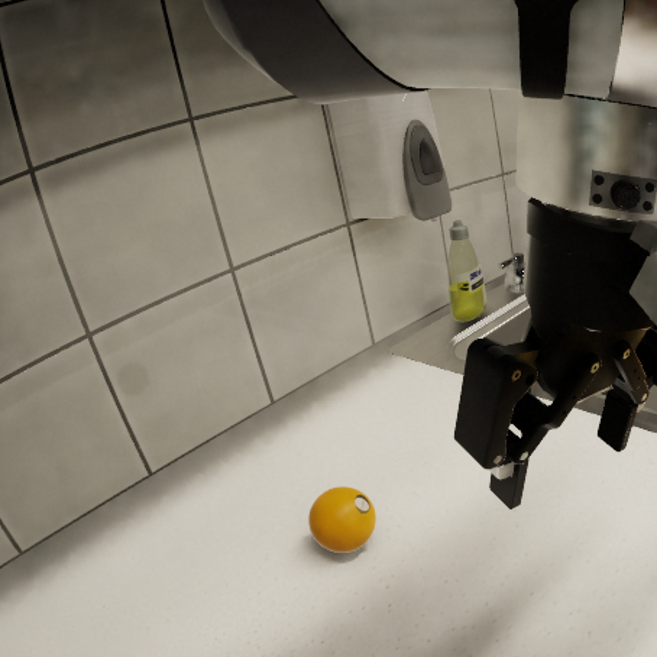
What's the front-to-back distance from the dispenser at (417, 183) to the dish soap bottle at (460, 277), relative to the camera, in m? Number only.
0.116
Which object, the orange fruit at (340, 521) or the spot at pixel (455, 165), has more distance to the camera?
spot at pixel (455, 165)
The spot at pixel (359, 608) — depth, in m? Number only.
0.407
distance from camera to the spot at pixel (421, 539), in m? Number only.
0.466
